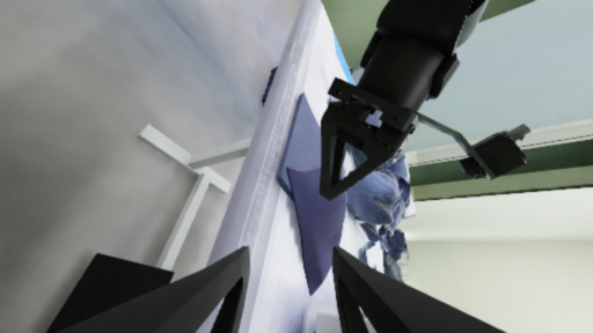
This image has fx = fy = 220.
Between the dark blue fabric panel seen at <298, 146> and point <408, 86>, the one closer to the camera is point <408, 86>.
Between point <393, 142> and point <312, 183>, the one closer to the camera is point <393, 142>.
Between point <254, 263> and point <244, 285>, the one closer to the camera is point <244, 285>.
Between point <336, 115> and point <383, 216>, the one closer to the camera is point <336, 115>.
As the crow flies, point <254, 263> to the dark blue fabric panel seen at <298, 146> is 144 millimeters.
